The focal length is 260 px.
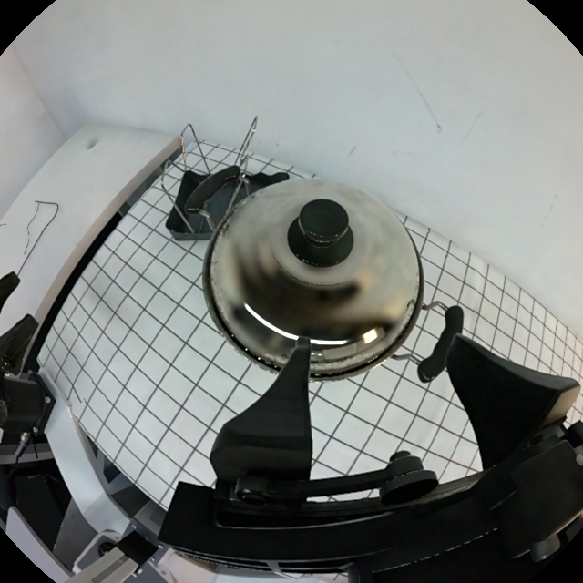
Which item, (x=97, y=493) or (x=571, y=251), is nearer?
(x=571, y=251)

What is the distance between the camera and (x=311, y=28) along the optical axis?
0.207 m

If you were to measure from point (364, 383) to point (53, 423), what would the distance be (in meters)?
0.530

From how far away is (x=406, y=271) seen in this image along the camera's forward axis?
207mm

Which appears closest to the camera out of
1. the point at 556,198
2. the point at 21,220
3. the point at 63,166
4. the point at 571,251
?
the point at 556,198

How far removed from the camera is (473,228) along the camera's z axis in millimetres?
354

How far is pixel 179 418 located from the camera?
0.303 m

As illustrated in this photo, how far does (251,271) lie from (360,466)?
11.37 inches

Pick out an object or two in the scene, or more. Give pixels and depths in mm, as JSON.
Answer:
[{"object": "silver pot lid", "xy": [267, 266], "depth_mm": 201}, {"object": "black rack", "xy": [182, 222], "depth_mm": 417}]

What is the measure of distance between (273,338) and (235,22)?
1.434 feet

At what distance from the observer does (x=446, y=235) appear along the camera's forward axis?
0.406 meters

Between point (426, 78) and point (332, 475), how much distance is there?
1.684ft

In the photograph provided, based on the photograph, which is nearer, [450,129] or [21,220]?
[450,129]

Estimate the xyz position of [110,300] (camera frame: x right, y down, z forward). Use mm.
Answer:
(-308, 15, 366)

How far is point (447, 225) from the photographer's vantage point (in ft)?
1.267

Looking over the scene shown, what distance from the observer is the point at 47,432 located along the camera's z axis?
10.33 inches

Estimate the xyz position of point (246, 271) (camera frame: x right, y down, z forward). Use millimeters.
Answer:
(-36, -16, 203)

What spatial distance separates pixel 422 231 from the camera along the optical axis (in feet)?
1.353
